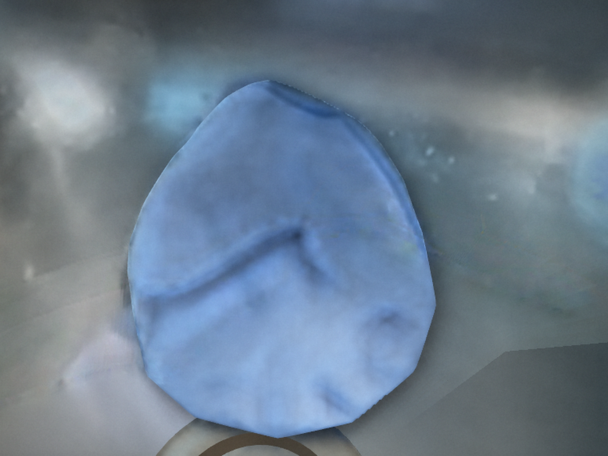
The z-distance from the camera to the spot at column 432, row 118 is 237mm.
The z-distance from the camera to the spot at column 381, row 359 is 175mm.
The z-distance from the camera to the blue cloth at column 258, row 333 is 173mm.
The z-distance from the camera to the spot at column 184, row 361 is 169mm.
